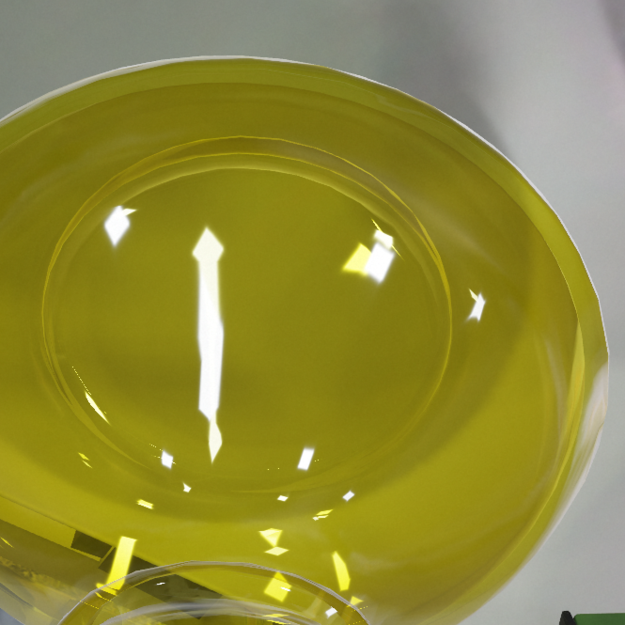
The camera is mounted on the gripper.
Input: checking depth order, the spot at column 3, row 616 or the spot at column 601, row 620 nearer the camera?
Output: The spot at column 601, row 620.
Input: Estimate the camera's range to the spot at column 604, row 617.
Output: 9.3 cm.
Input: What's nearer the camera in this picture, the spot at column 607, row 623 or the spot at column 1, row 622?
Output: The spot at column 607, row 623.
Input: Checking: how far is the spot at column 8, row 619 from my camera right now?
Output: 97.8 cm.
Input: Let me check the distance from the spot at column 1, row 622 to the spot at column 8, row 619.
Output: 1.5 cm.
